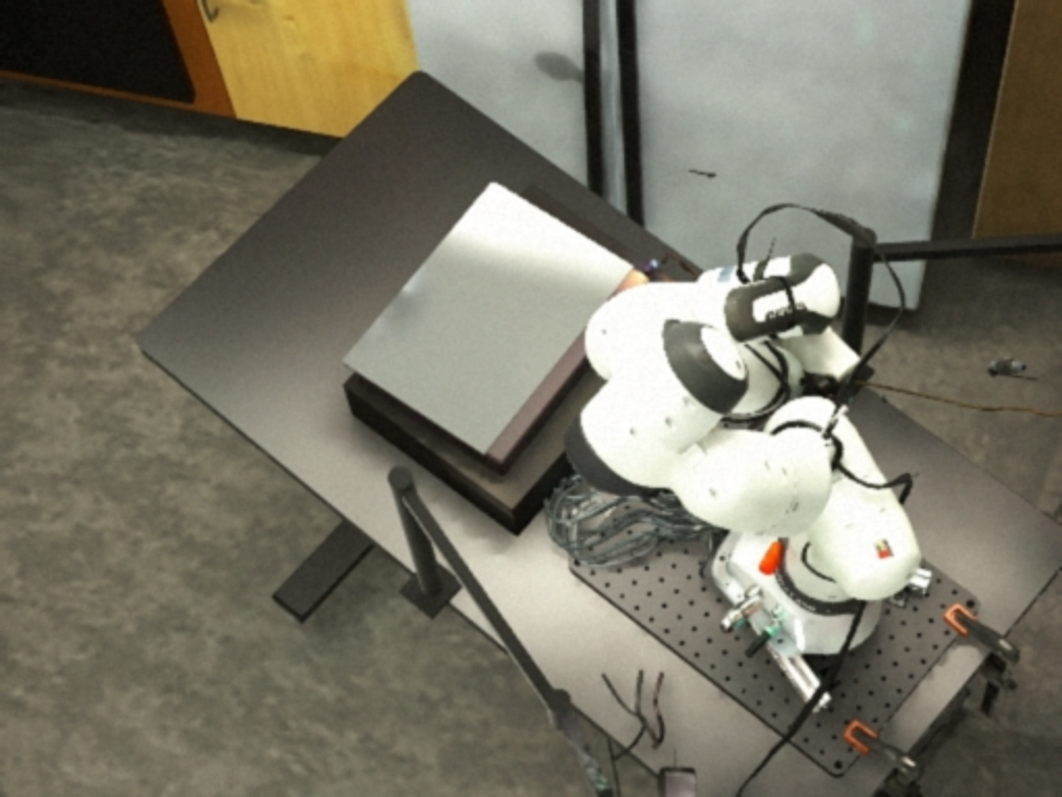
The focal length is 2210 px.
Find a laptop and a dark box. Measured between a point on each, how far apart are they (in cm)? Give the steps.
Laptop: pixel (467, 304), depth: about 297.5 cm
Dark box: pixel (534, 468), depth: about 291.1 cm
Gap across the image: about 23.6 cm
Depth gap = 297.5 - 291.1 = 6.4 cm
Total distance = sqrt(gap across the image^2 + depth gap^2) = sqrt(23.6^2 + 6.4^2) = 24.5 cm
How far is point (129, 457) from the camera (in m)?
3.975
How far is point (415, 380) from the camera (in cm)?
292.9
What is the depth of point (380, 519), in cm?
299.5
